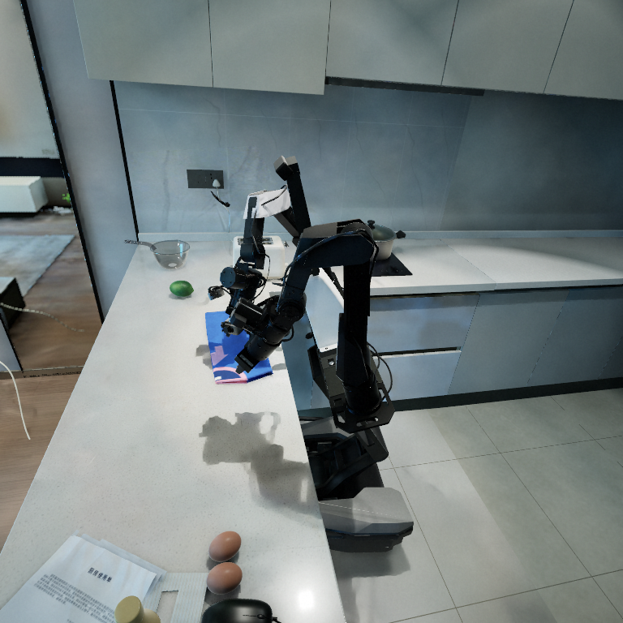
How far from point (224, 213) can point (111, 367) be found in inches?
43.30

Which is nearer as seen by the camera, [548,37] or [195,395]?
[195,395]

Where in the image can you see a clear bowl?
(169, 256)

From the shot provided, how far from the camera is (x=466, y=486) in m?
1.857

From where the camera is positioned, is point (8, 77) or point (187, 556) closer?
point (187, 556)

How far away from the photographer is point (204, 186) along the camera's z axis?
1.917m

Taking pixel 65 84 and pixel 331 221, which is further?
pixel 331 221

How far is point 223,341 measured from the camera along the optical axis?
1290 millimetres

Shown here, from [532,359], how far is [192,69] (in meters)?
2.192

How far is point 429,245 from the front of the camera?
87.55 inches

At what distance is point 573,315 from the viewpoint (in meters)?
2.101

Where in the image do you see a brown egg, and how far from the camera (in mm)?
(229, 579), 659 mm

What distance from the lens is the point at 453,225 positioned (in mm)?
2324

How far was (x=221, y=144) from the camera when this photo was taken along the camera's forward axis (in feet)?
6.050

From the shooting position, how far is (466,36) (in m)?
1.496

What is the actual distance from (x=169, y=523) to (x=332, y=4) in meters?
1.641

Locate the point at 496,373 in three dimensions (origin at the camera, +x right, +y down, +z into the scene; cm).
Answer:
(105.0, 35.3, 221.9)

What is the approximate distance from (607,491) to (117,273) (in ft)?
8.852

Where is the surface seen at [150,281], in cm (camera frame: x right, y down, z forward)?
(-67.5, -12.7, 163.4)

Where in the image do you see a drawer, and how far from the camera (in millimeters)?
(447,316), 1924 millimeters
